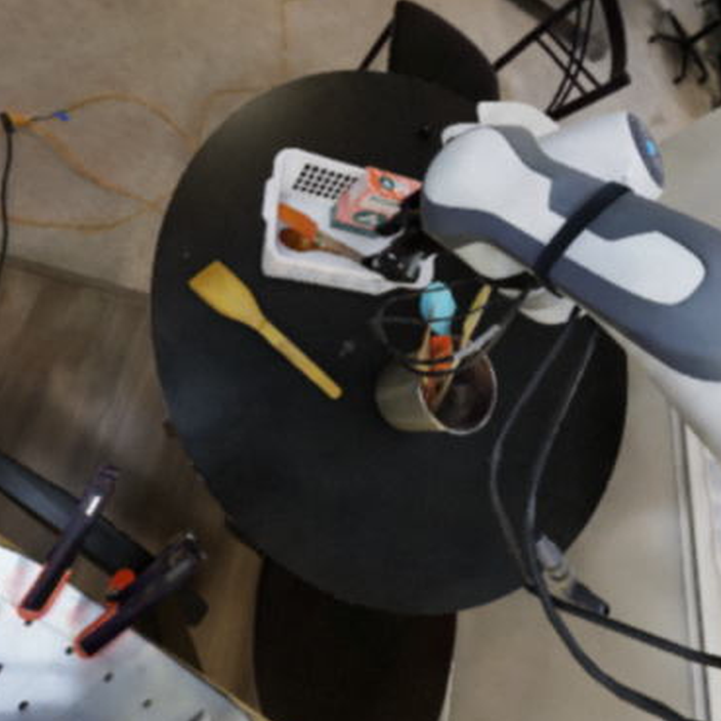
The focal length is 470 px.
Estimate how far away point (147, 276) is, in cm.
140.3
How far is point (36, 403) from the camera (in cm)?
120.1
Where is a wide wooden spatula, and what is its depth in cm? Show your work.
Pixel: (243, 305)
Endpoints: (201, 271), (341, 392)
Size in the image = sqrt((341 - 201)^2 + (392 - 271)^2) = 185 px
Actual size ≈ 29.4 cm
Depth = focal length * actual size / size in the image = 470 * 29.4 / 185 = 74.7 cm
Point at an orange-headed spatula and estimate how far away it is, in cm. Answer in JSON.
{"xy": [303, 223], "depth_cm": 77.5}
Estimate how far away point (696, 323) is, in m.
0.193
